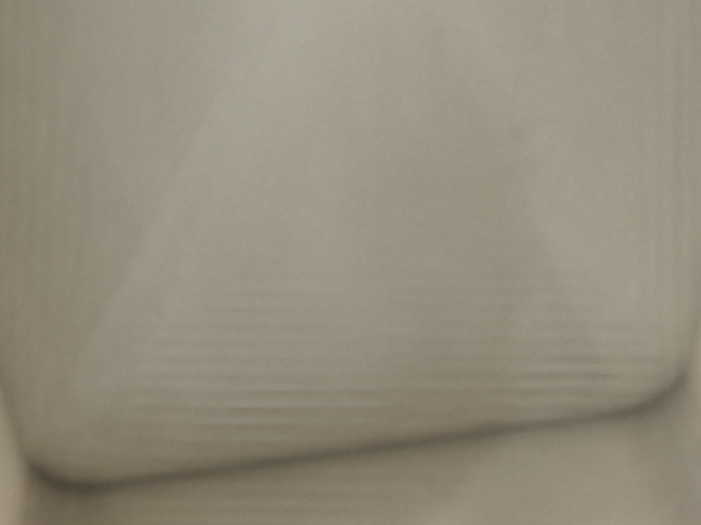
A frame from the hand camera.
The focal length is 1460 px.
Q: Checking: how far is pixel (625, 240) from my camera right now in centimeters?
A: 28.4
Q: Checking: how far is pixel (404, 50) from my camera right now in centimeters?
A: 24.3
Q: Checking: how far is pixel (17, 265) from my camera right now in centimeters?
A: 26.6
Q: Checking: how far is pixel (524, 137) from my camera right now in centimeters?
A: 26.1
